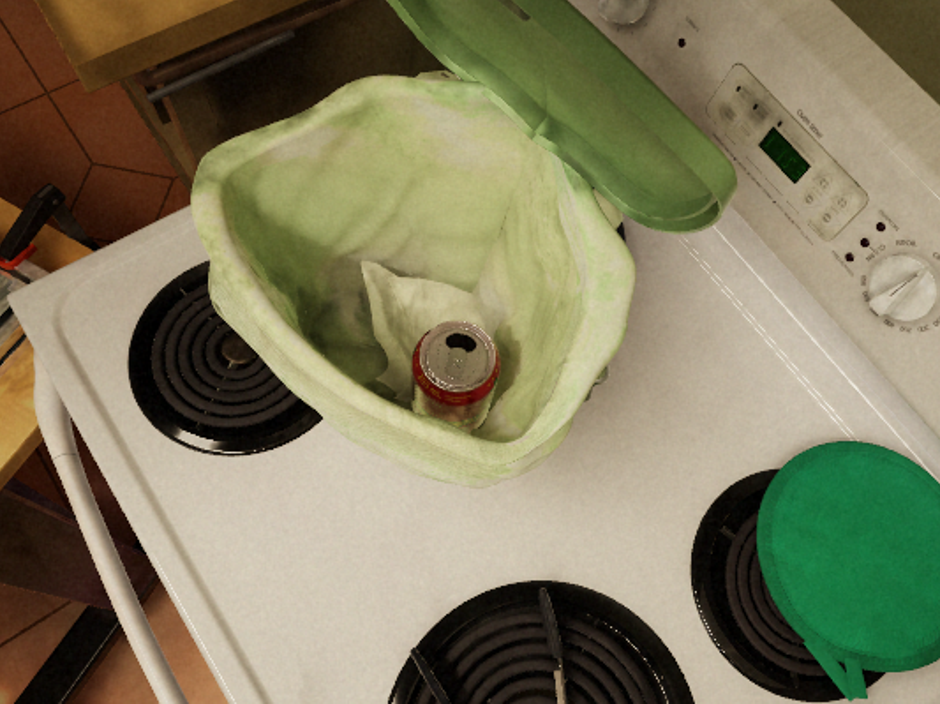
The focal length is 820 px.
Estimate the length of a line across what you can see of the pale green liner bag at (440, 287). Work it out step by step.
True size ≈ 28.1 cm
Edge pixels: (267, 125), (574, 412)
Apparent size = √((574 − 267)² + (412 − 125)²) = 420 px
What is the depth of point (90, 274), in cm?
73.8
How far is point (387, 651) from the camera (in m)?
0.642
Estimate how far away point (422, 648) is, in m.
0.643
